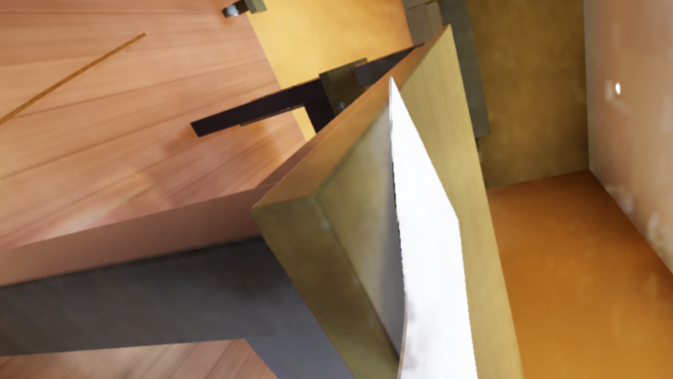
does the point at 277,239 sit further than 140 millimeters away from the lens
Yes or no?
=> no
does the white paper at 430,369 sit further than 300 millimeters away from the lens
Yes or no?
=> no
does the point at 203,114 sit further than 650 millimeters away from the lens
Yes or no?
=> yes
does the point at 367,231 sit further than 50 millimeters away from the lens
Yes or no?
=> yes
